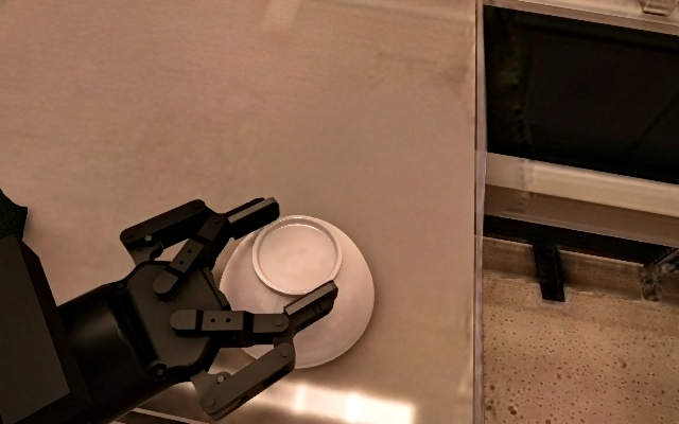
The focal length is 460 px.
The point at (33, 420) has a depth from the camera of 7.4 inches.
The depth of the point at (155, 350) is 10.4 inches.
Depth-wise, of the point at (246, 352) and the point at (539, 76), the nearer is the point at (246, 352).
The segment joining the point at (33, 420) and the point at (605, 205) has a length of 43.4 inches.
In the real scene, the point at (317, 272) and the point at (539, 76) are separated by 29.9 inches, point to point.
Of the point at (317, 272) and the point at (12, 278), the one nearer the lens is the point at (12, 278).
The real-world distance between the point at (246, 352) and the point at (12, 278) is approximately 6.8 inches.
